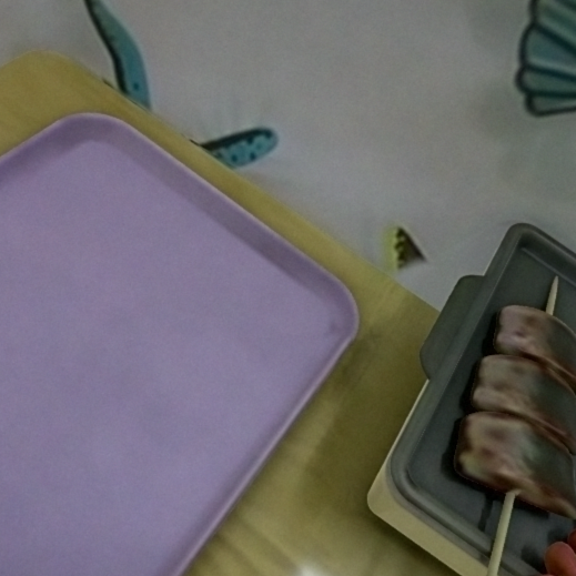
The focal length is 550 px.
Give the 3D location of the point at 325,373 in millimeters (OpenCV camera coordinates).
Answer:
(21, 49, 310)

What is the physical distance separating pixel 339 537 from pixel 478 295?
0.472 feet

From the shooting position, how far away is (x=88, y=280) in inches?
12.20

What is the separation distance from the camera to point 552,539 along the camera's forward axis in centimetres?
23.3

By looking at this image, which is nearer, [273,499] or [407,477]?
[407,477]

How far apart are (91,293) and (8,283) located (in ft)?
0.139

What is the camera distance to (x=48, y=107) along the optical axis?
382mm

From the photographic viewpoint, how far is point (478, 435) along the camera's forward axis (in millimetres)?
237

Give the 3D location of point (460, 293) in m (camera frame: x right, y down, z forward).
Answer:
(0.087, 0.005, 0.289)

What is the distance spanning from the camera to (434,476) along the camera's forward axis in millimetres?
234

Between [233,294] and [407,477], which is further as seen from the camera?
[233,294]

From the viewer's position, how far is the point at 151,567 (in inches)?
9.11

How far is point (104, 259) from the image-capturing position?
321mm

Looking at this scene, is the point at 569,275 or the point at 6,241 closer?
the point at 6,241

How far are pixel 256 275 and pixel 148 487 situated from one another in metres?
0.147

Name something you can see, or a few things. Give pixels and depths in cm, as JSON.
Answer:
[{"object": "dark chunk skewer", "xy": [536, 385], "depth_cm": 25.8}]

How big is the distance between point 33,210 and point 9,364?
10.0 cm

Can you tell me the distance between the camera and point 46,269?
1.004 feet
